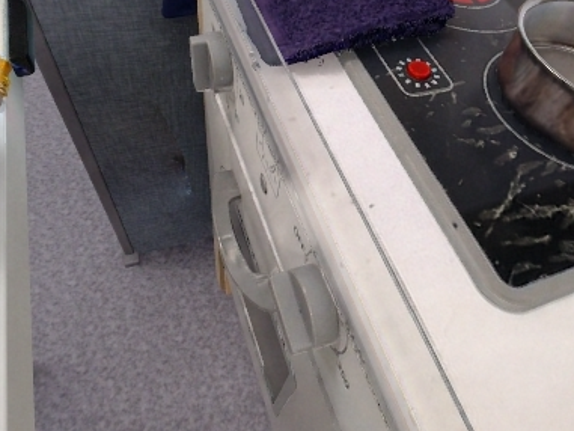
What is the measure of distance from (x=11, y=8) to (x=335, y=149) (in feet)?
0.56

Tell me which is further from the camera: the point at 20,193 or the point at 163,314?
the point at 163,314

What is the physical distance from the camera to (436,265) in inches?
6.19

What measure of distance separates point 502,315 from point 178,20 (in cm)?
43.6

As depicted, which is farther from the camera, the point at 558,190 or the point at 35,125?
the point at 35,125

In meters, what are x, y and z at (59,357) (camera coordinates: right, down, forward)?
(-0.378, 0.237, 0.725)

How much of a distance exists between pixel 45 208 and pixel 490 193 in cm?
89.8

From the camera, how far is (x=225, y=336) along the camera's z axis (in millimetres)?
771

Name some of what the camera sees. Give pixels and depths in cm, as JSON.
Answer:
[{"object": "oven knob", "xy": [211, 61], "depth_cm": 27.5}]

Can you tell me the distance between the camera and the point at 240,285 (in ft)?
0.99

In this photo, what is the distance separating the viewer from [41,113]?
99.7cm

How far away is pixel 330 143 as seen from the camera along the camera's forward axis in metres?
0.18

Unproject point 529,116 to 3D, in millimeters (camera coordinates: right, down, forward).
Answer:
(112, -46, 191)

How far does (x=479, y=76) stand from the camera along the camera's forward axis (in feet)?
0.70

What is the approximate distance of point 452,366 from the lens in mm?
138

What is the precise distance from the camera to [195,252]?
2.797ft

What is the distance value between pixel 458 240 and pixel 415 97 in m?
0.08

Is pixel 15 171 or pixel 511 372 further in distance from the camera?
pixel 15 171
